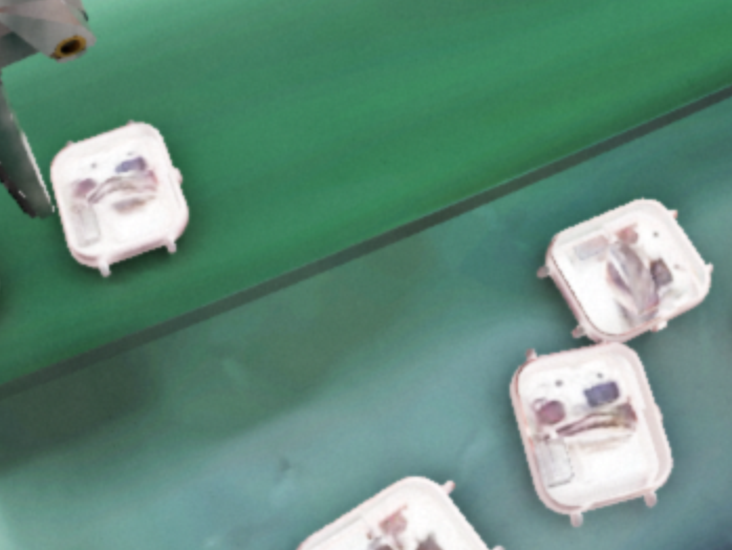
Prompt: What's the depth of the point at column 298, row 360 in this frame? Measure in cm.
Response: ~24.1 cm.

Prompt: how far away is the point at column 577, row 460 from the camera in this shot
Measure in cm.
Response: ~22.4 cm.

Prompt: How far is it from the point at column 693, row 418 over to the point at column 575, row 509? Measure in cm.
Response: ~5.0 cm.

Prompt: What's the range from the camera to the point at column 311, row 336? Measure in cm.
Response: ~24.5 cm.

Prompt: So how far is the point at column 298, row 360 from the point at column 621, row 378? Measure in cm.
Response: ~9.4 cm.

Prompt: Estimate how far from the lens the point at column 183, row 448 is. Measure in cm.
Response: ~22.8 cm.

